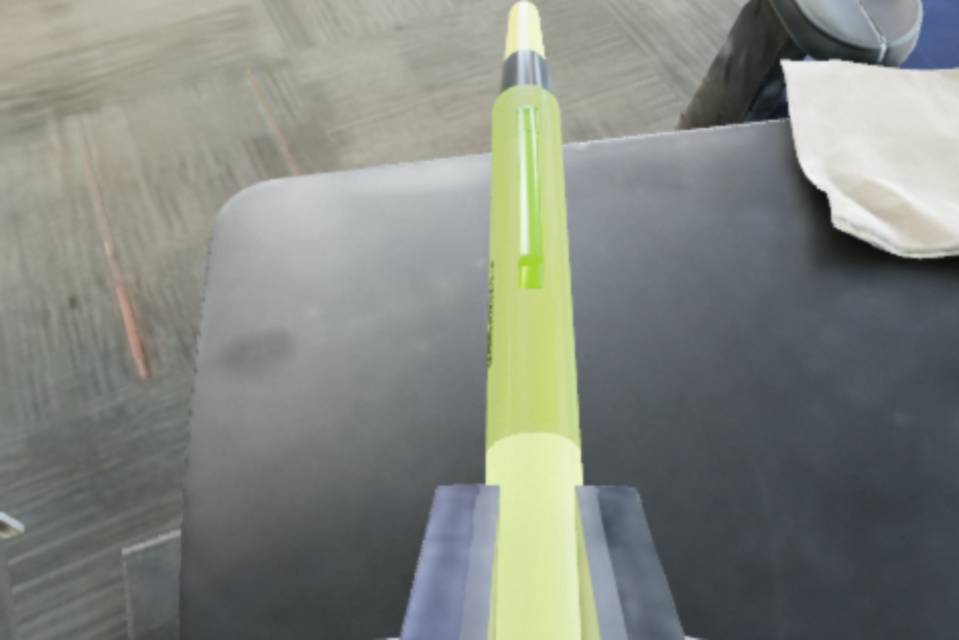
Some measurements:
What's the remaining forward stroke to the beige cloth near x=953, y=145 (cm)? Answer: 22.9
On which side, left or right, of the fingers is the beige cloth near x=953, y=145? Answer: right
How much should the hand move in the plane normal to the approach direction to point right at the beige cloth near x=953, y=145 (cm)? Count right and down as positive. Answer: (17.1, -4.4)
